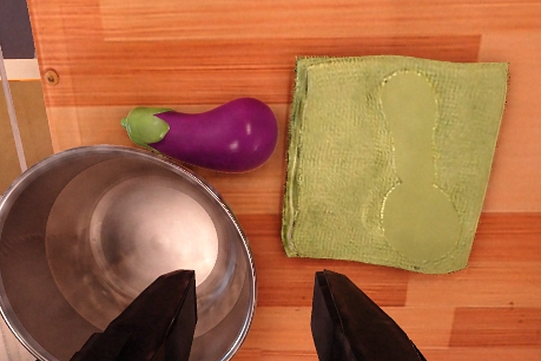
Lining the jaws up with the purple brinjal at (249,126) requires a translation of 3 mm left and 58 mm up.
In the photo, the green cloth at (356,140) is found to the right of the gripper.
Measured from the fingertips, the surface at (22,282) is 117 mm away.
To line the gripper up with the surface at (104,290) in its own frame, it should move 91 mm left and 38 mm down.
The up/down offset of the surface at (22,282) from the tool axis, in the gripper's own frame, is 14 mm down.
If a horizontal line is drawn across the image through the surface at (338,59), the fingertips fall below it.
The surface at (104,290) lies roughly 118 mm from the fingertips.
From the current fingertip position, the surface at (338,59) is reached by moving 39 mm right, 88 mm up and 58 mm forward.
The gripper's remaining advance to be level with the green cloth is 60 mm.
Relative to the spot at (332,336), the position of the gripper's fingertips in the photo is higher.
